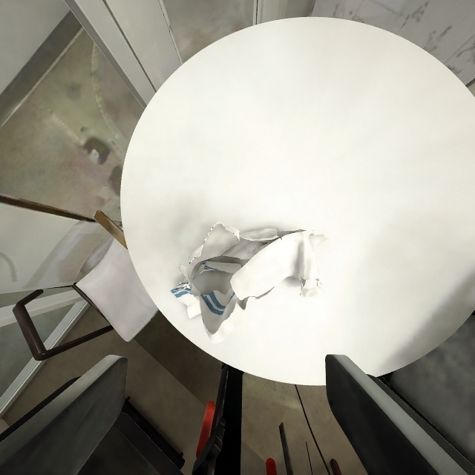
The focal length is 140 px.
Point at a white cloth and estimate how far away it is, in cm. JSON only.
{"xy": [293, 257], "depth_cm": 24.1}
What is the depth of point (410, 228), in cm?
30.7
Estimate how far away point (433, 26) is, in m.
0.603
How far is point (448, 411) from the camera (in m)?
0.322
